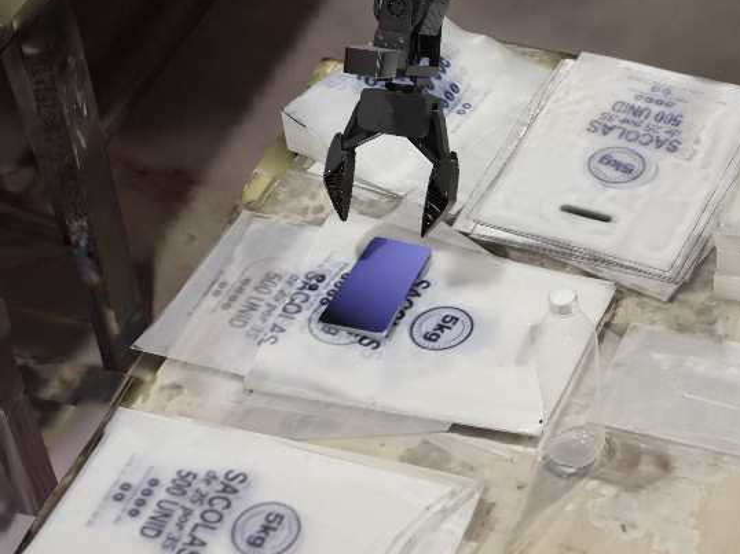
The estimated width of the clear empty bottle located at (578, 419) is 0.2 ft.
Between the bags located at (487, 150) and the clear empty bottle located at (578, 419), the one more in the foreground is the clear empty bottle.
